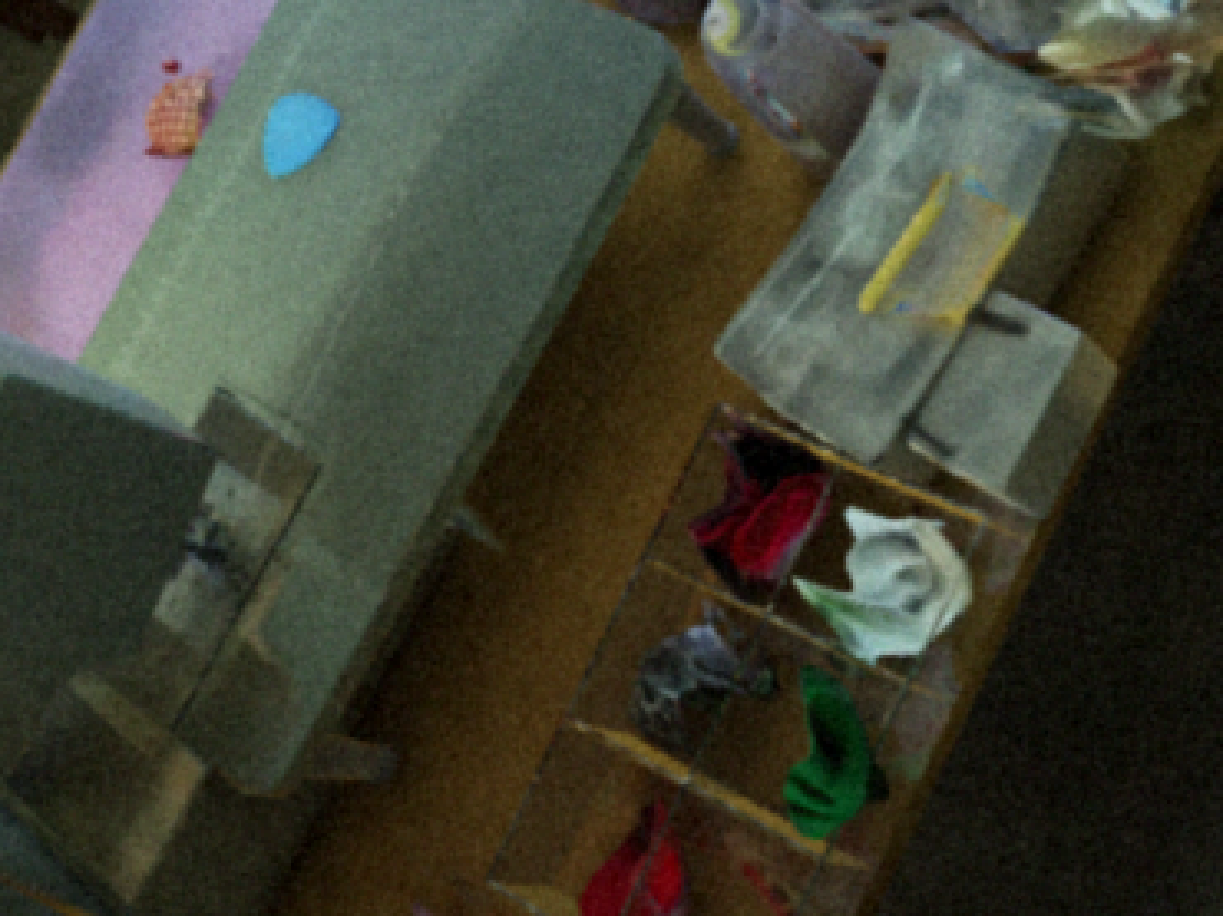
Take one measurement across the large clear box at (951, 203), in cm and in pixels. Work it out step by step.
Physical size ≈ 18.0 cm
Endpoints: (820, 439), (1025, 73)
Size in the image = √((1025 - 820)² + (439 - 73)²) = 420 px
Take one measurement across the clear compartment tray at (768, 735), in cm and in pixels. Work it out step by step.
Physical size ≈ 15.1 cm
Endpoints: (595, 652), (905, 801)
Size in the image = √((905 - 595)² + (801 - 652)²) = 344 px
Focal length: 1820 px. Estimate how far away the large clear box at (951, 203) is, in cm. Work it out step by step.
Depth = focal length · physical size / size in the image = 1820 · 18.0 / 420 = 78.0 cm
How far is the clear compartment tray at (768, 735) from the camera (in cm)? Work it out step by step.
Depth = focal length · physical size / size in the image = 1820 · 15.1 / 344 = 79.9 cm
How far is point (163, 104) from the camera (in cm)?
104.7
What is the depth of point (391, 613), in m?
0.822
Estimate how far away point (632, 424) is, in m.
0.890
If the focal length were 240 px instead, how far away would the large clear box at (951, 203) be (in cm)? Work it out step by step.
Depth = focal length · physical size / size in the image = 240 · 18.0 / 420 = 10.3 cm
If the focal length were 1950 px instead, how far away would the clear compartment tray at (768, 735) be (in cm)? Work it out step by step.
Depth = focal length · physical size / size in the image = 1950 · 15.1 / 344 = 85.6 cm
